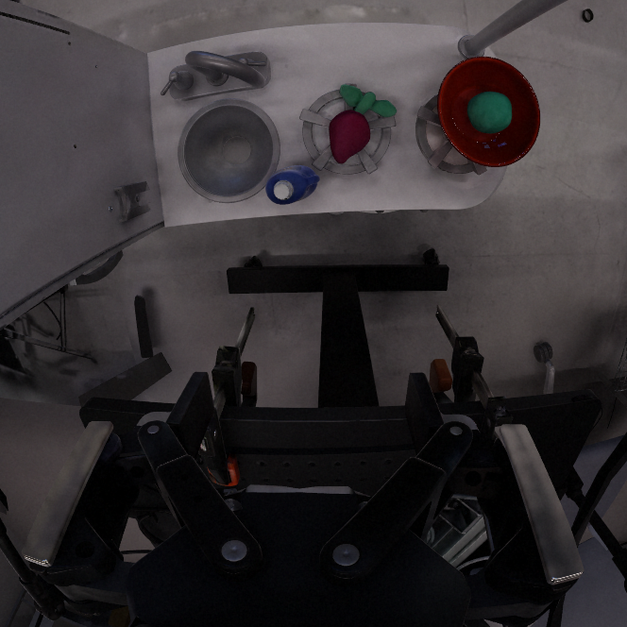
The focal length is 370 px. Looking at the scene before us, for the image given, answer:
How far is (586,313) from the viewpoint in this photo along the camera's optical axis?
1075mm

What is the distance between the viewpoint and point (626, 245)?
959mm

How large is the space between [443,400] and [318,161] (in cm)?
37.4

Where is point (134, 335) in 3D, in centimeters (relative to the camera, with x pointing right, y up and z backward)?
(-60.9, -7.6, -117.0)

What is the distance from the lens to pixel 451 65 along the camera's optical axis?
0.451m

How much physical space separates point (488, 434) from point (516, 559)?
0.842 ft

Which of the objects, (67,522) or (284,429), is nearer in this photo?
(67,522)

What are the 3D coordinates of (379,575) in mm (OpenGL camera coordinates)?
(14, -60, -69)

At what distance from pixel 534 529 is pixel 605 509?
1411mm

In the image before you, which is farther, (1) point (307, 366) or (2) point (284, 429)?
(1) point (307, 366)

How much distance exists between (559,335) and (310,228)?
3.072 ft

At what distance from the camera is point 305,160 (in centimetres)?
52.9

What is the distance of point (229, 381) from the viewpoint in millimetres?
366

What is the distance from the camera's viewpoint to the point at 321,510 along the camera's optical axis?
89 millimetres

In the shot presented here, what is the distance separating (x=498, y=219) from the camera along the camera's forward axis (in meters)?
0.965

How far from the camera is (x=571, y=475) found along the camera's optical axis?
1.291 ft

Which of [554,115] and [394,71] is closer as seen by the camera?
[394,71]
